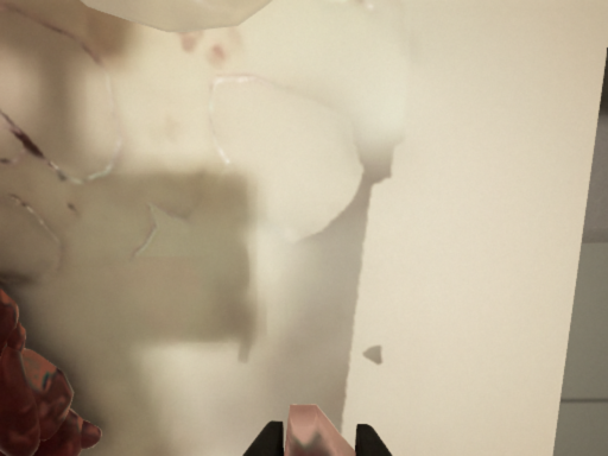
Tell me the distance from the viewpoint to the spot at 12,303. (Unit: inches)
7.7 inches

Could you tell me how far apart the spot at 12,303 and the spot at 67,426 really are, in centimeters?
5.6 centimeters

